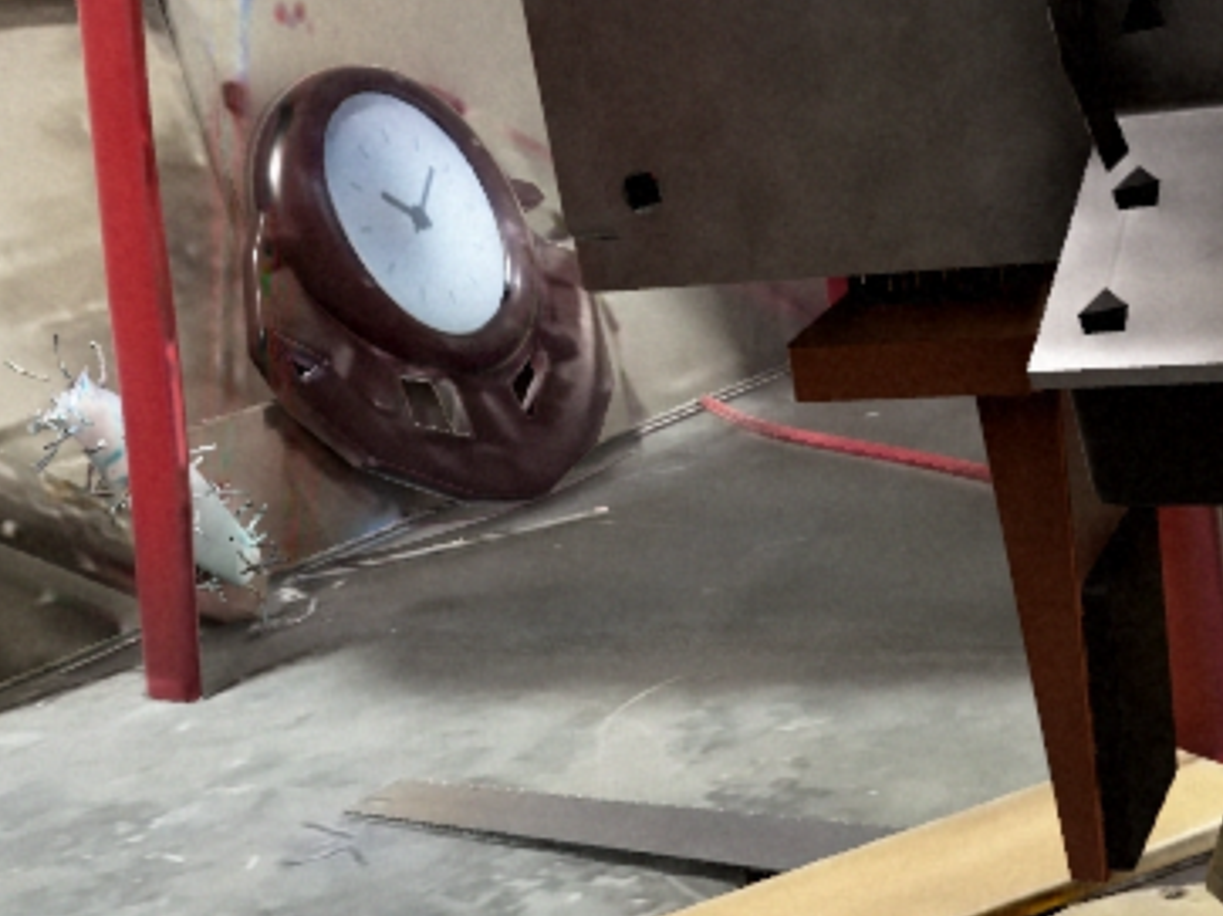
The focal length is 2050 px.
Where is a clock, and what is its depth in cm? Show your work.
Position in the image: (356, 211)
Edges: (248, 142), (580, 461)
Size in the image = sqrt((580 - 248)**2 + (461 - 142)**2) = 460 px
Real size ~ 29.2 cm
Depth = focal length * real size / size in the image = 2050 * 29.2 / 460 = 130.1 cm
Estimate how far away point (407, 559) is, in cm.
118.5
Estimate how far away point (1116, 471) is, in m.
0.174
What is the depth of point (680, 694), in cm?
86.9
